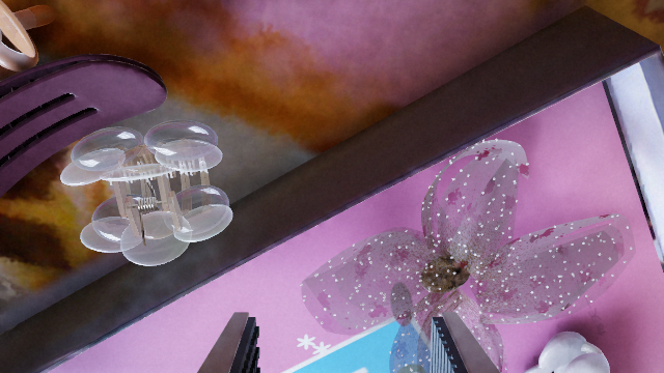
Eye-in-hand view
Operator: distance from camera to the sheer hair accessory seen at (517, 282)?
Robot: 21.6cm
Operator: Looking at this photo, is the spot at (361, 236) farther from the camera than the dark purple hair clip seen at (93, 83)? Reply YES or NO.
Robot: YES
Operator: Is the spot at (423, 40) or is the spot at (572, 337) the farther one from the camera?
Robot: the spot at (572, 337)
